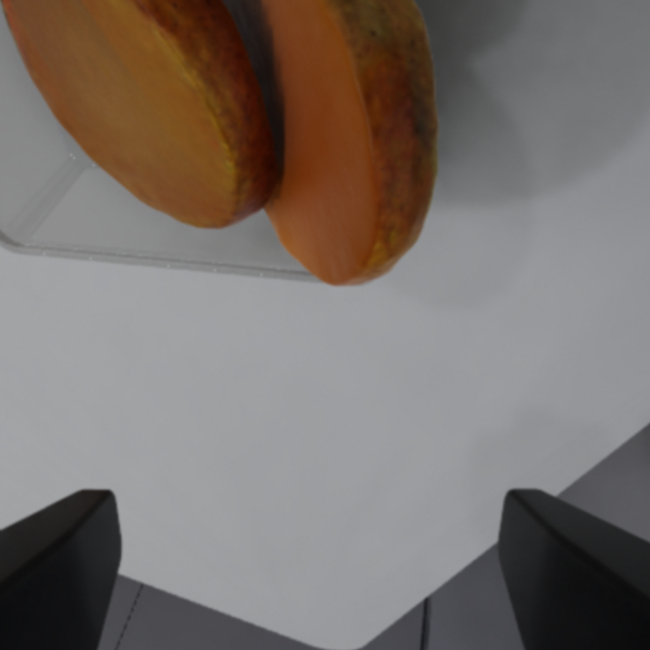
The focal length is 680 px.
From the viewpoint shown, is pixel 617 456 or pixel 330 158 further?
pixel 617 456

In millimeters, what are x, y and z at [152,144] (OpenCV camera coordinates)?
(-51, -53, 198)

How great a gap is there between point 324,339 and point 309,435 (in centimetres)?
7.0

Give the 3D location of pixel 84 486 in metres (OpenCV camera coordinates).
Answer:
(-0.155, 0.104, 0.429)

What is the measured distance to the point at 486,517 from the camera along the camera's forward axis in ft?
1.200

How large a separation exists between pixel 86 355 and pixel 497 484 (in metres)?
0.219

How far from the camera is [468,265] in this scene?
0.259 m

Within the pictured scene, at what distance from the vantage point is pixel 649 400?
11.29 inches

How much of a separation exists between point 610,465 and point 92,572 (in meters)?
0.965

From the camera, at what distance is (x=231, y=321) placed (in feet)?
0.993

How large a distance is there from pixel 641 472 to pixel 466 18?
80.0cm

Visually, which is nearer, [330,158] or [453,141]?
[330,158]

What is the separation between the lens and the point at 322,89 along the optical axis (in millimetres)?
150

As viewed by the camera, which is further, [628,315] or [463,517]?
[463,517]

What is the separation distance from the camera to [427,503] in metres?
0.368

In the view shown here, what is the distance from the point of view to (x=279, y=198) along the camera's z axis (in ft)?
0.668

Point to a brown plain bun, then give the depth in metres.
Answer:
(178, 146), 0.188 metres

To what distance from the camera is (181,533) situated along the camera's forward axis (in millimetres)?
446
